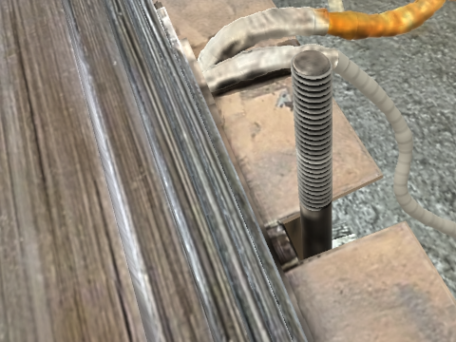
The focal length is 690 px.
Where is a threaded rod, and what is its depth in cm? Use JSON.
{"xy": [311, 88], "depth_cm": 19.5}
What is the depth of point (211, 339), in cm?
15.0
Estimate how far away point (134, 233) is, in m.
0.172
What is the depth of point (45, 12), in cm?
22.1
